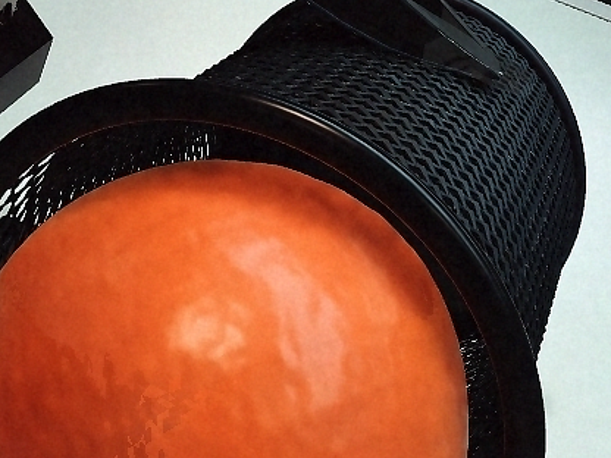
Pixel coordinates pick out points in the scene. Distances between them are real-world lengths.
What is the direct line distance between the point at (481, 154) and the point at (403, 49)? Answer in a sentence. Between the point at (481, 154) and the point at (403, 49), the distance is 0.025 meters.
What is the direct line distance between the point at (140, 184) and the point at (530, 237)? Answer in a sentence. Between the point at (140, 184) and the point at (530, 237), the distance is 0.063 meters.
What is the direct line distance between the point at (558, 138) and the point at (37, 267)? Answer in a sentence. Between the point at (558, 138) and the point at (37, 267), the distance is 0.109 meters.
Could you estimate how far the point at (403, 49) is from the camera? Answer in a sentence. Relative to the camera, the point at (403, 49) sits at a depth of 0.167 meters.
